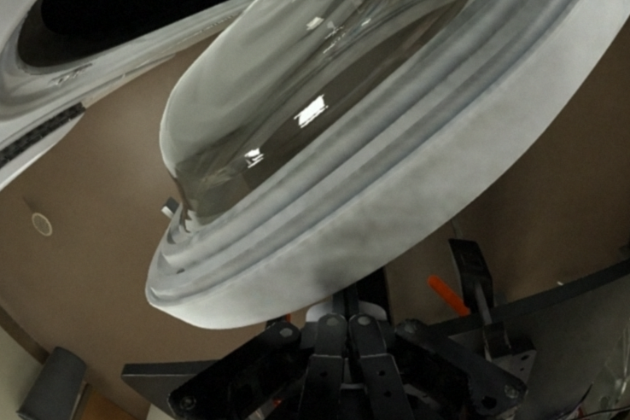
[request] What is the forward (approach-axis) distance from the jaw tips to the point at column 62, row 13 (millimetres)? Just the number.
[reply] 169
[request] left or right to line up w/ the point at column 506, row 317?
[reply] right
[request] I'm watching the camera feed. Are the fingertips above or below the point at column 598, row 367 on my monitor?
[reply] above
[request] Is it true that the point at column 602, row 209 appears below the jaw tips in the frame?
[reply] no
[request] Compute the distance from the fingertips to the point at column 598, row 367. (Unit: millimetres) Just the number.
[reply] 428
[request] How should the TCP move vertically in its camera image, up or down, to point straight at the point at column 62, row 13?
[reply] up
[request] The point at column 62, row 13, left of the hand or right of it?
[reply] left
